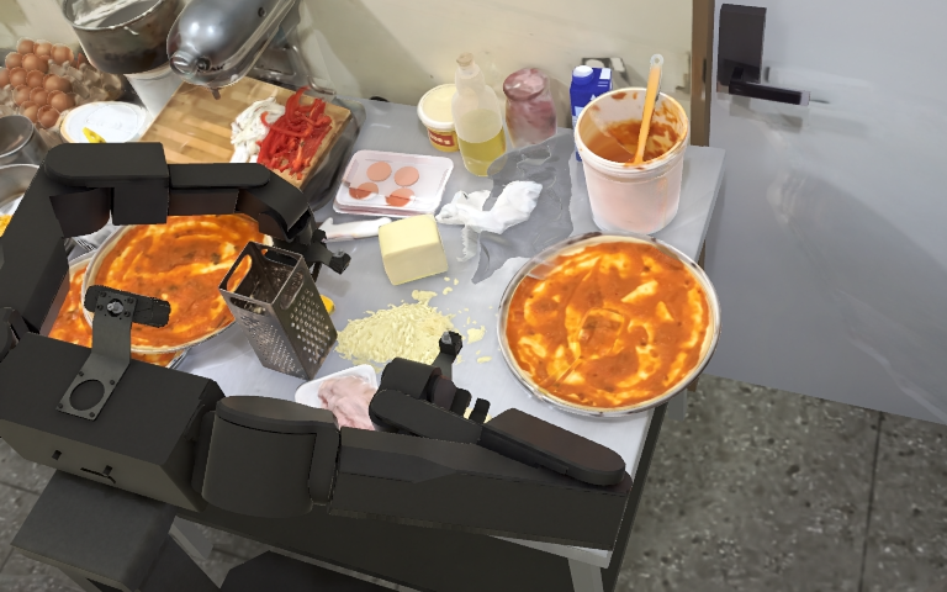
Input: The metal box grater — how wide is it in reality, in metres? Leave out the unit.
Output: 0.14
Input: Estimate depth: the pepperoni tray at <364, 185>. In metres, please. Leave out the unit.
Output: 1.90
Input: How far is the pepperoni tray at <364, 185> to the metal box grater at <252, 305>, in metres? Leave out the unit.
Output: 0.36
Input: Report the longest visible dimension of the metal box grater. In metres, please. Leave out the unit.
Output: 0.24
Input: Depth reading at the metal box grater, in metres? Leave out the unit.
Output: 1.65
